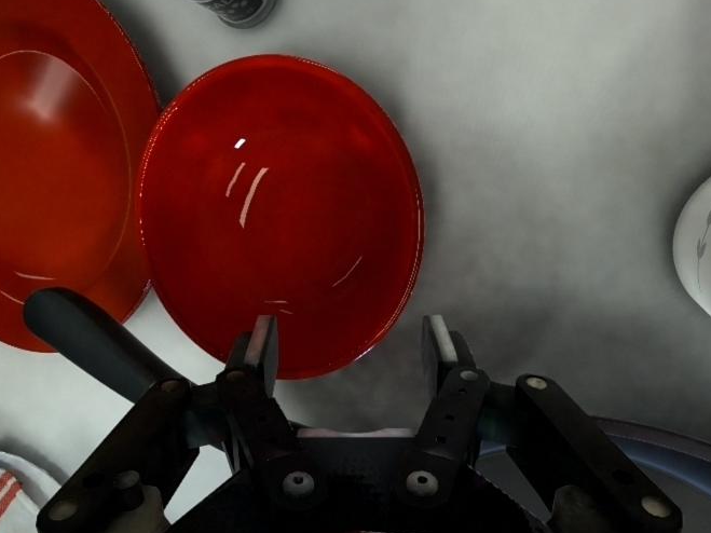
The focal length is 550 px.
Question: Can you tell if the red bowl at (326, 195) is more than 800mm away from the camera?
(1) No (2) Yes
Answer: 1

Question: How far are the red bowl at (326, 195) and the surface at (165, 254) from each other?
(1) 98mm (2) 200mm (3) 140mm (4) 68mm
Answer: 1

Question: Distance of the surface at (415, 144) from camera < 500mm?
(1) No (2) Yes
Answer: 2

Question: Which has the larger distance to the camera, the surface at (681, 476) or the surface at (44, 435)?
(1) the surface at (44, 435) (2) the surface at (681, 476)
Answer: 1

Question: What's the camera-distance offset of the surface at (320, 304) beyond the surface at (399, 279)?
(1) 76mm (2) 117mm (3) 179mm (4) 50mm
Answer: 4

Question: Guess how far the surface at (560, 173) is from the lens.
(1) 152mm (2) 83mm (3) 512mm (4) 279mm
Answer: 4

